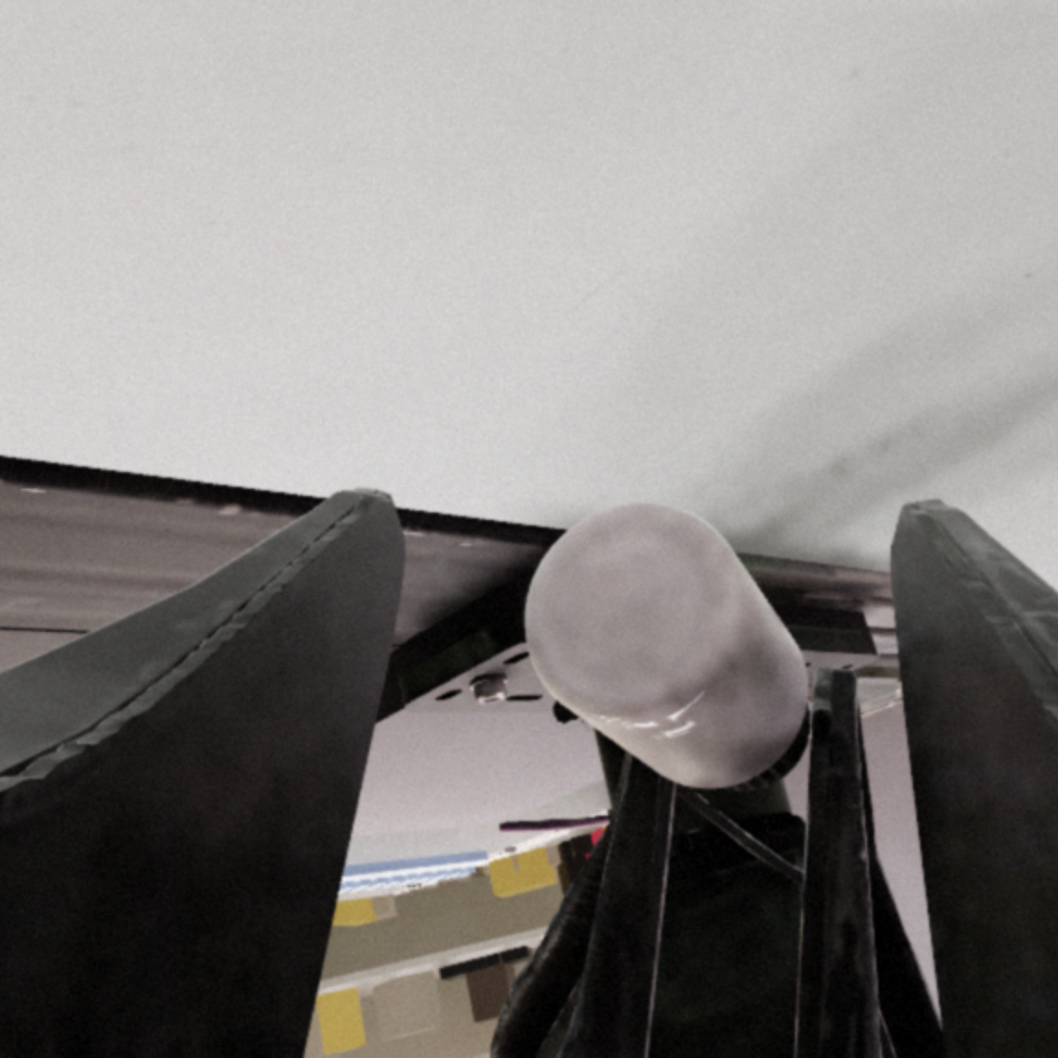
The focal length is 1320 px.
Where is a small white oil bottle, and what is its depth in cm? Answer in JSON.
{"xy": [623, 641], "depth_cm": 11.0}
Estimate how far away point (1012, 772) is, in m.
0.10
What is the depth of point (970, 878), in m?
0.11
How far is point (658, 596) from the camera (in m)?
0.11
